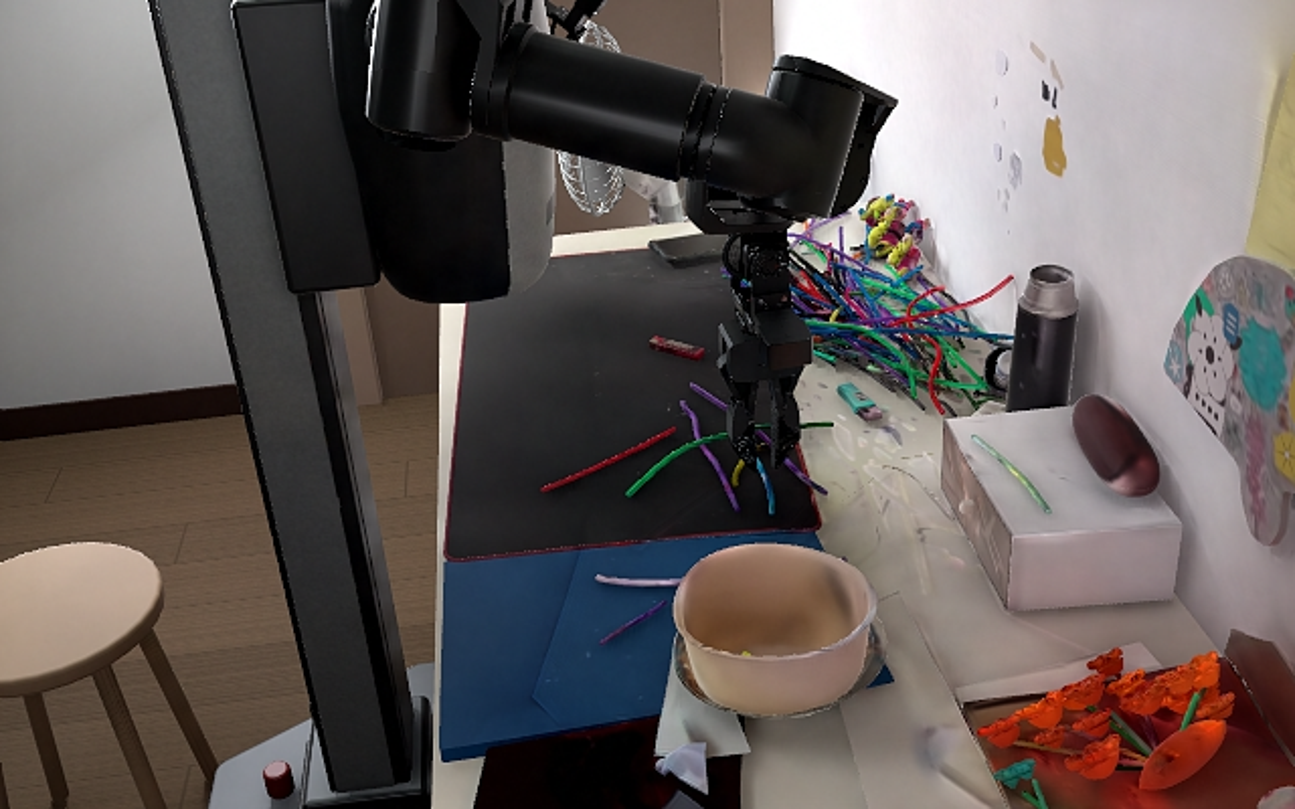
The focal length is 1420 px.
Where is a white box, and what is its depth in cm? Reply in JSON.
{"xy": [1075, 555], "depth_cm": 131.7}
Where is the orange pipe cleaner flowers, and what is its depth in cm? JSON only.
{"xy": [1166, 771], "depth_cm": 109.9}
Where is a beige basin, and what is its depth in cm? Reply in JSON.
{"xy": [804, 636], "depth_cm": 128.9}
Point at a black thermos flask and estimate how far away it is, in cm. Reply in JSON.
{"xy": [1037, 369], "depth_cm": 150.9}
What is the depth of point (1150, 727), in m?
1.159
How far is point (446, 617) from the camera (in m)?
1.387
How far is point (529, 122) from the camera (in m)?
1.083
